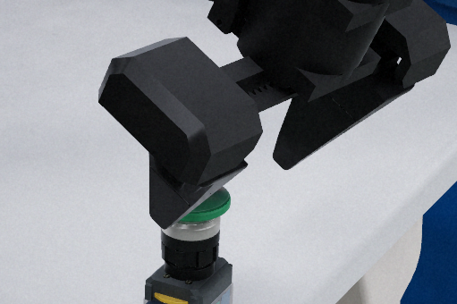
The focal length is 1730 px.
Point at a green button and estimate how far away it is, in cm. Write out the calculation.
Position in the image: (182, 282)
Endpoints: (154, 271), (232, 271)
Apparent span = 232 - 154 = 78 px
Physical span ~ 4.0 cm
Distance from the camera = focal length * physical span / apparent span = 1730 * 4.0 / 78 = 88.7 cm
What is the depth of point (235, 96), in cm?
72.3
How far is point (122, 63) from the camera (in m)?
0.716
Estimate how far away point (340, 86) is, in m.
0.766
